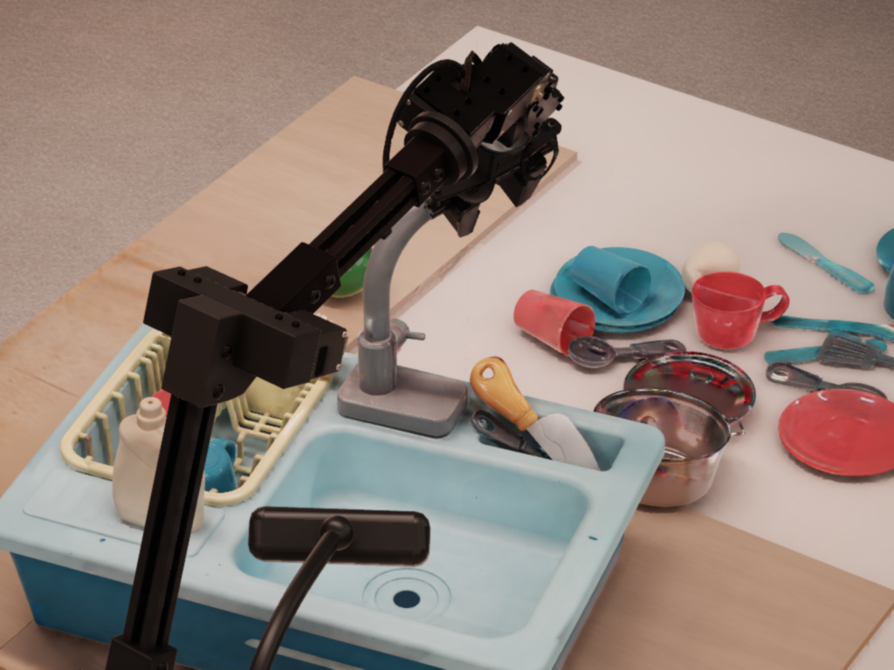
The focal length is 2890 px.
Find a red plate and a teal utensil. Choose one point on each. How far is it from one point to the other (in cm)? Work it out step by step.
Red plate: at (862, 435), depth: about 217.1 cm
Teal utensil: at (796, 353), depth: about 225.3 cm
Difference in the image plane: about 7.3 cm
Depth difference = 225.3 - 217.1 = 8.2 cm
Distance = sqrt(difference in the image plane^2 + depth difference^2) = sqrt(7.3^2 + 8.2^2) = 11.0 cm
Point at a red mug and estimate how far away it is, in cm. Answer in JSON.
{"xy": [731, 324], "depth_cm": 223.8}
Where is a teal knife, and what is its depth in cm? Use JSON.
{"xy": [808, 252], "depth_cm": 236.9}
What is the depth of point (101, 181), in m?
3.817
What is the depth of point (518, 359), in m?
2.248
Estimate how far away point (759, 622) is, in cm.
199.1
